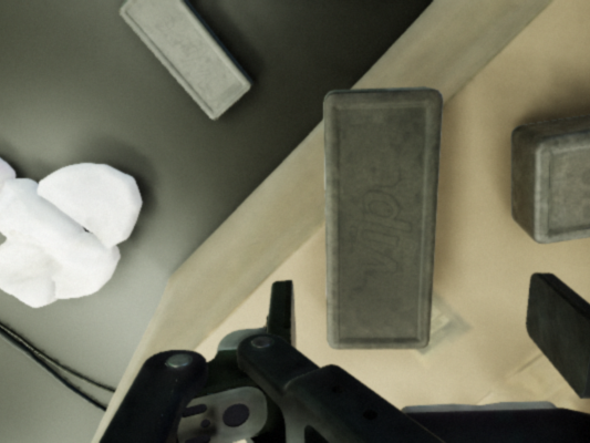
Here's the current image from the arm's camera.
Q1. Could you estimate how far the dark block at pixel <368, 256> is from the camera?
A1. 9.1 in

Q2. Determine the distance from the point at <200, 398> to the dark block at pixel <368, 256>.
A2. 5.4 in

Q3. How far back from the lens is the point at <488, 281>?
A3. 10.5 in

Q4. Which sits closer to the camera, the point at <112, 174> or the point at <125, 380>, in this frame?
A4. The point at <125, 380>

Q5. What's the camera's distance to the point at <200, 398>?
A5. 4.3 in

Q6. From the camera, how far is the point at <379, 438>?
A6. 3.1 in

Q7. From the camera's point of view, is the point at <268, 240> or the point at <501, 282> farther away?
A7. The point at <268, 240>

